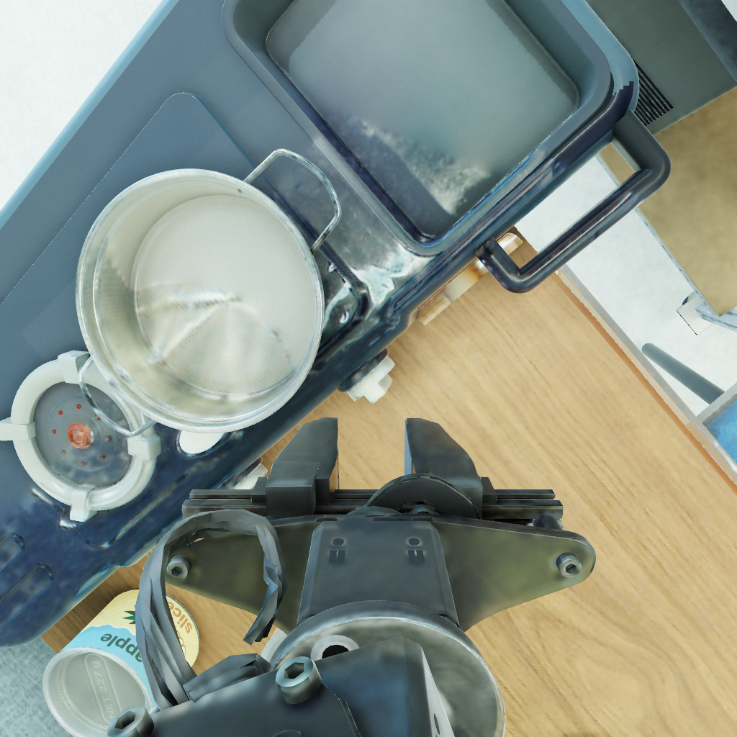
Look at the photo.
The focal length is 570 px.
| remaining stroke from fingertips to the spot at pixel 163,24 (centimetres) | 8 |
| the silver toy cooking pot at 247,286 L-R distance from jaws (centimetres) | left by 5 |
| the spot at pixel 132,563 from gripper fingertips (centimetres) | 19 |
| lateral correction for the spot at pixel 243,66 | left |
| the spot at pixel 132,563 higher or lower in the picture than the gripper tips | lower |
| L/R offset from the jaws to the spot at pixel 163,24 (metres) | left by 0.09 |
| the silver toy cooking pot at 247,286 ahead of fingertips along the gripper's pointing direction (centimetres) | 6 |
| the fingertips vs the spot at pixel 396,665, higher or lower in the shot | higher |
